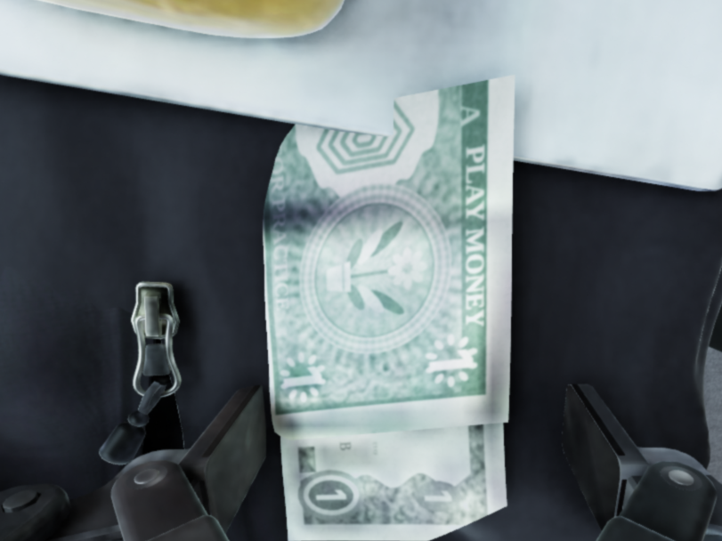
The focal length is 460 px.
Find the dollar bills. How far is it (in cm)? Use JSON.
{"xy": [340, 301], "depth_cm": 11.6}
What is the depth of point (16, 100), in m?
0.088
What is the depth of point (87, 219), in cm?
9.9
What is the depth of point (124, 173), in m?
0.100
